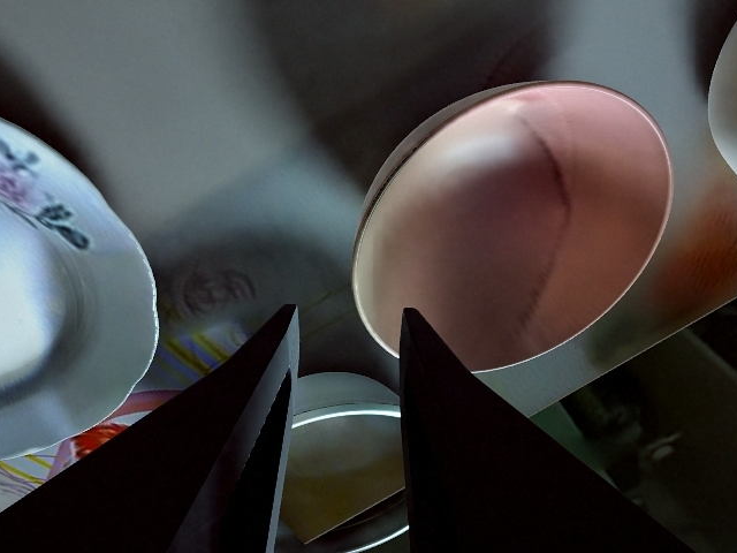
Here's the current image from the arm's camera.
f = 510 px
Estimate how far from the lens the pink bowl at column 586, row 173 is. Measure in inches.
Depth: 7.5 in.
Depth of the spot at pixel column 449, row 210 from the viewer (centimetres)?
Somewhere near 20.9 cm.
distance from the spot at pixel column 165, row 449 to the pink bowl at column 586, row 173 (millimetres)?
Close to 178 mm.
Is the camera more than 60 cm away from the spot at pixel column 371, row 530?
no
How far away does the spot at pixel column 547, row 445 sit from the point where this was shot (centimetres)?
The spot at pixel column 547, row 445 sits about 6.4 cm away.
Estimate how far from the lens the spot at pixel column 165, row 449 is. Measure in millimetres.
Somewhere near 59 mm.
